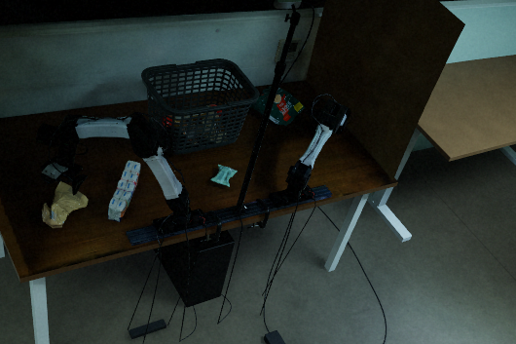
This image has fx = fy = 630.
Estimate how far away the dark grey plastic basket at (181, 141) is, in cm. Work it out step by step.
Actual span ≈ 36.7 cm
Opposite edges: (196, 61), (211, 147)
Apparent span = √((211 - 196)² + (147 - 61)²) = 87 px
Distance = focal length · actual span / apparent span = 630 · 36.7 / 87 = 265.8 cm
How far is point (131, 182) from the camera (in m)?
2.396
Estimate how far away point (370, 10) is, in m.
2.743
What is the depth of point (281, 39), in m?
3.009
